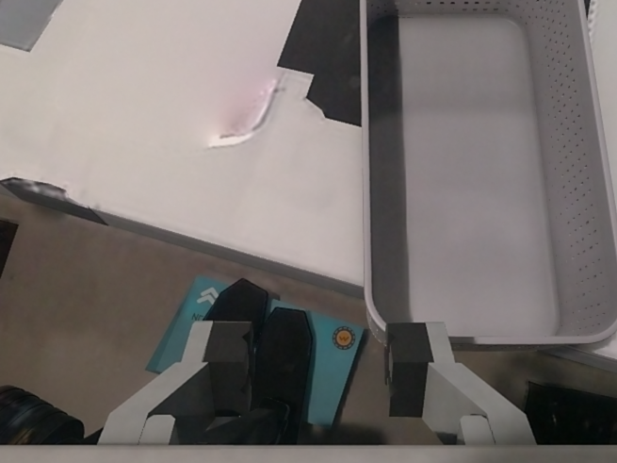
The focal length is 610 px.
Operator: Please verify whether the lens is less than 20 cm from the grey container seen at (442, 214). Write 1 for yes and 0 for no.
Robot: 0
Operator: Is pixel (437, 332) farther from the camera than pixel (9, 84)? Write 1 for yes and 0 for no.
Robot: 0
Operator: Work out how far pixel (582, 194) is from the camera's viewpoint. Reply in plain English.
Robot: Roughly 22.5 cm from the viewpoint.
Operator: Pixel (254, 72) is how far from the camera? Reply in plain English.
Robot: I'd estimate 29.2 cm.
